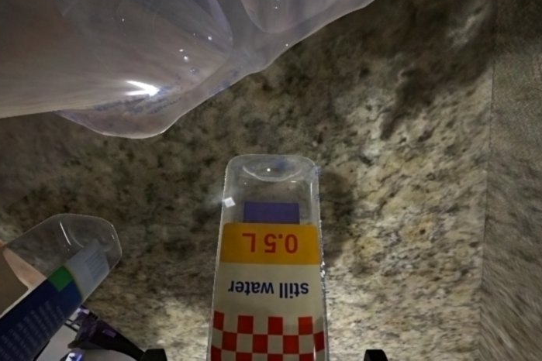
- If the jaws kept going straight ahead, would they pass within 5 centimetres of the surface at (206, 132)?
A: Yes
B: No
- B
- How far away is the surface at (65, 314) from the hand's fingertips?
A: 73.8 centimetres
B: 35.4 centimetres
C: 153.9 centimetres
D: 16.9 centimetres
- D
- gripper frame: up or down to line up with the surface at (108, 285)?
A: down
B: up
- A
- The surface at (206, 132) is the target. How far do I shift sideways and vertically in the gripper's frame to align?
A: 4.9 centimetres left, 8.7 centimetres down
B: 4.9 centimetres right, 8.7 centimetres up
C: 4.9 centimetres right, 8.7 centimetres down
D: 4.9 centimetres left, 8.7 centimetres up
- D
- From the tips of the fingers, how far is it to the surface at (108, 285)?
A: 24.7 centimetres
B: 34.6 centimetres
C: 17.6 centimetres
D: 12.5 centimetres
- A
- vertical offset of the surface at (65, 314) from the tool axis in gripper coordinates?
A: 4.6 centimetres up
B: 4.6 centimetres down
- B
